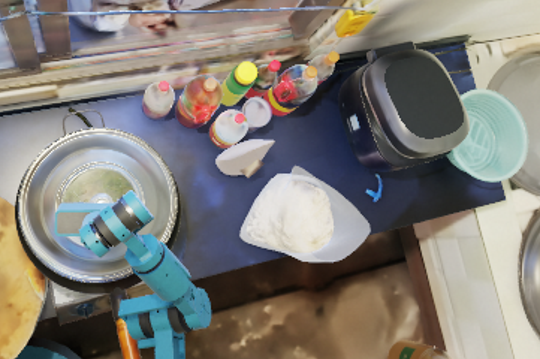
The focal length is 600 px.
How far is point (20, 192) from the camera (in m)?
1.30
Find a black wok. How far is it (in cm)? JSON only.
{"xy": [120, 293], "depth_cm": 131.3}
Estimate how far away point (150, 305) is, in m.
1.11
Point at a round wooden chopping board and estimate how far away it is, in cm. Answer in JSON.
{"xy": [2, 289], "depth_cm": 140.9}
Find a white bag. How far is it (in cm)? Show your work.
Pixel: (270, 217)
Opposite edges: (258, 195), (350, 254)
Size in the image = sqrt((350 - 258)^2 + (254 - 195)^2) = 109 px
Real size: about 29.4 cm
Depth = focal length * real size / size in the image = 600 * 29.4 / 109 = 161.8 cm
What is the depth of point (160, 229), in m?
1.38
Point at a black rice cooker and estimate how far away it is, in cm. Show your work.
Pixel: (394, 84)
Opposite edges: (380, 46), (420, 164)
Size in the image = sqrt((420 - 380)^2 + (164 - 46)^2) = 125 px
Real size: about 34.0 cm
Depth = focal length * real size / size in the image = 600 * 34.0 / 125 = 163.2 cm
